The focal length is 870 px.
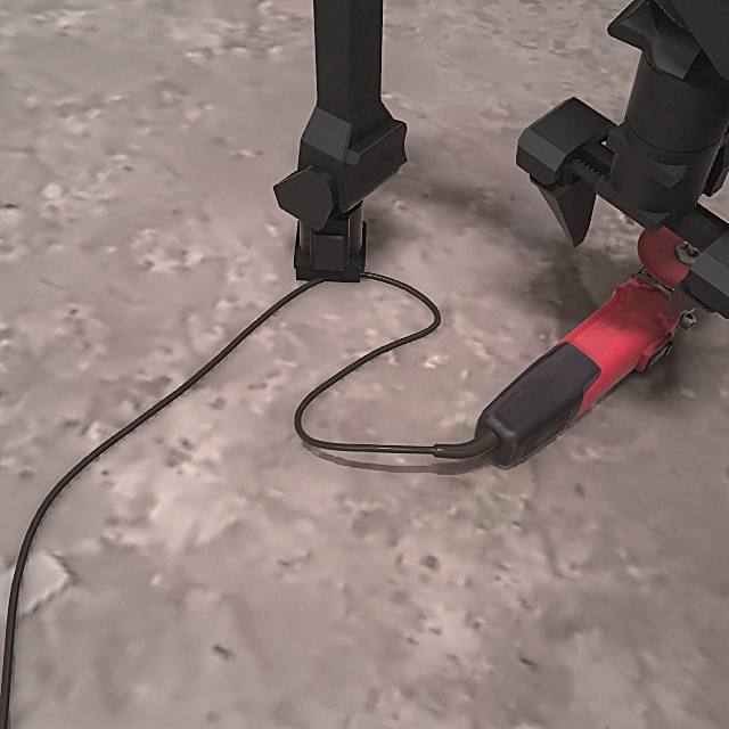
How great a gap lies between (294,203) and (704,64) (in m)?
0.365

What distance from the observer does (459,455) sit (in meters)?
0.635

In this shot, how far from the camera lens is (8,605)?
0.595 metres

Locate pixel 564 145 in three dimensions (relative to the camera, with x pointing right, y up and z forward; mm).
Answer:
(131, 144, 573)

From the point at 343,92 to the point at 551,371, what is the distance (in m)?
0.263

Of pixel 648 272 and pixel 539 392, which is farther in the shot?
pixel 648 272

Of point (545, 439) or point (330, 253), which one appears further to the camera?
point (330, 253)

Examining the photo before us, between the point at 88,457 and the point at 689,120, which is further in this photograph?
the point at 88,457

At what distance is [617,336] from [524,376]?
0.087 m

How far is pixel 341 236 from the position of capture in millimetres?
751

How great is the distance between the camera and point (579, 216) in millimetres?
627

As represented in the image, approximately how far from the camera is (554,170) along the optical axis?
1.883ft

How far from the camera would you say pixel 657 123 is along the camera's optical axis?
480 millimetres

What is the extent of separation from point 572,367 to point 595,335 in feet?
0.127

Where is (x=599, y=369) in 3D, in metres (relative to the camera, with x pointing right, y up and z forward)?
(0.183, -0.004, 0.680)

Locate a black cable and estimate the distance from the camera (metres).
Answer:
(17,583), 0.605 metres

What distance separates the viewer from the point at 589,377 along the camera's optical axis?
0.675 metres

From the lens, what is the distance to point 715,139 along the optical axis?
48.9 centimetres
